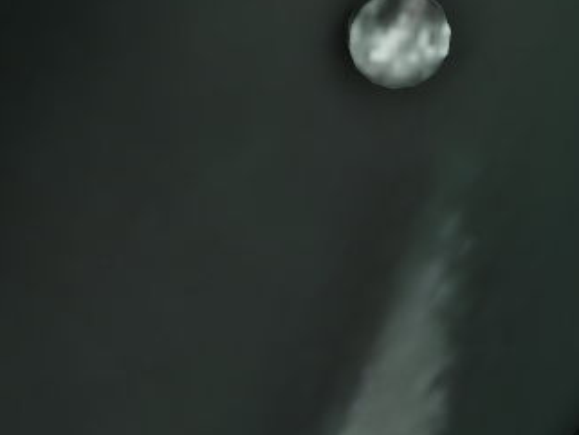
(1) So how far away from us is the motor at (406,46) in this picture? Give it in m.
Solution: 0.113 m
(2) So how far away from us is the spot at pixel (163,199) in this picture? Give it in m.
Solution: 0.119 m
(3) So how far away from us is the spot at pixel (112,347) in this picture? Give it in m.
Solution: 0.124 m
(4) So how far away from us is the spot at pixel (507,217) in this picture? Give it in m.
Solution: 0.122 m
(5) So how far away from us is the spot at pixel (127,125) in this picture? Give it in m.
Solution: 0.117 m
